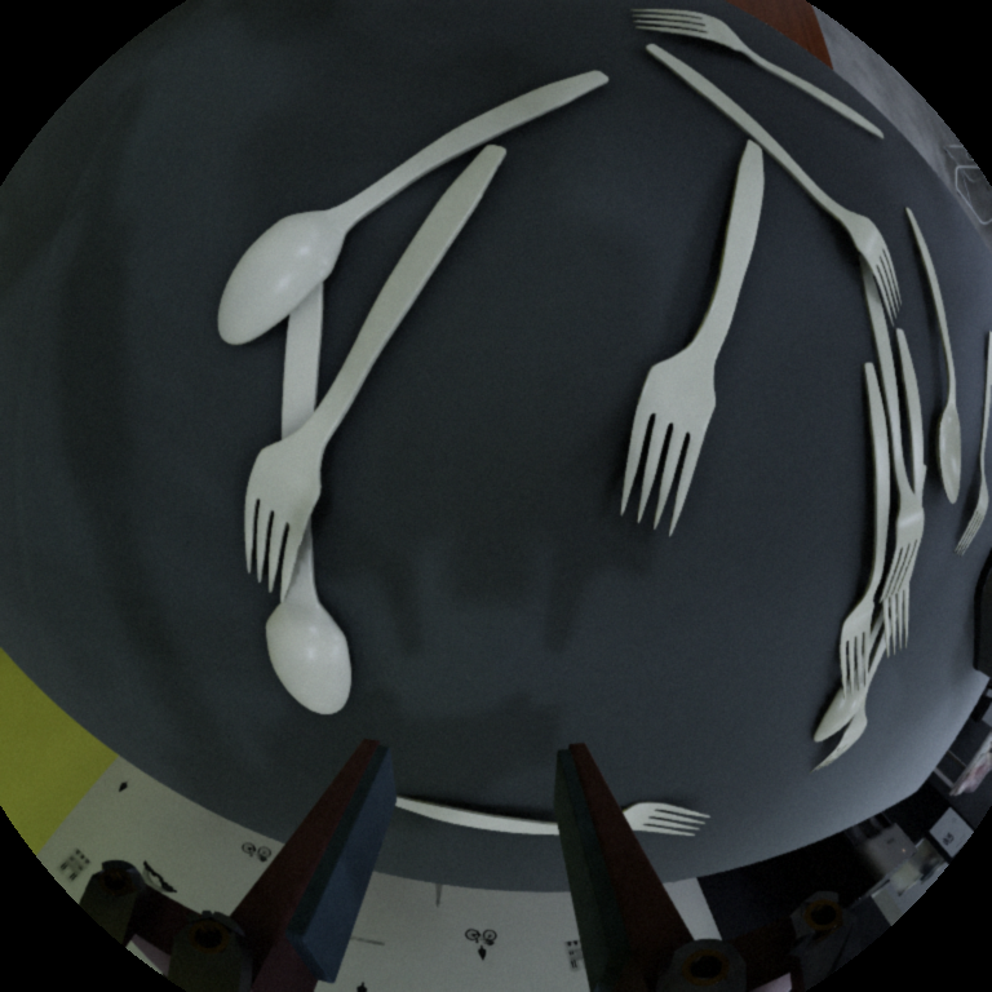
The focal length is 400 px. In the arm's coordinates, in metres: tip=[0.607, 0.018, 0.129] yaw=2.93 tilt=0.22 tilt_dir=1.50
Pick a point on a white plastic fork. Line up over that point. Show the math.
White plastic fork: at (528, 824)
Where the gripper would land: (475, 668)
Gap right in the image ≈ 0.022 m
Gap up in the image ≈ -0.093 m
Image right, in the arm's axes = (cos(yaw), sin(yaw)) = (cos(2.93), sin(2.93)) = (-0.978, 0.210)
Image up, in the arm's axes = (-sin(yaw), cos(yaw)) = (-0.210, -0.978)
Move = gap right · image right + gap up · image up = 0.022 · (-0.978, 0.210) + (-0.093) · (-0.210, -0.978) = (-0.002, 0.096) m
Target = tip + move = (0.607, 0.018) + (-0.002, 0.096) = (0.605, 0.114) m
Length of the move = √((-0.002)² + 0.096²) = 0.096 m
Already lined up (within 0.02 m)? 0.096 ≥ 0.02, so no
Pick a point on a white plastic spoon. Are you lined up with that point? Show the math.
White plastic spoon: at (314, 678)
Where the gripper would land: (475, 668)
Gap right in the image ≈ -0.057 m
Gap up in the image ≈ 0.001 m
Image right, in the arm's axes = (cos(yaw), sin(yaw)) = (cos(2.93), sin(2.93)) = (-0.978, 0.210)
Image up, in the arm's axes = (-sin(yaw), cos(yaw)) = (-0.210, -0.978)
Move = gap right · image right + gap up · image up = -0.057 · (-0.978, 0.210) + 0.001 · (-0.210, -0.978) = (0.056, -0.013) m
Target = tip + move = (0.607, 0.018) + (0.056, -0.013) = (0.663, 0.005) m
Length of the move = √(0.056² + (-0.013)²) = 0.057 m
Lined up (within 0.02 m)? 0.057 ≥ 0.02, so no
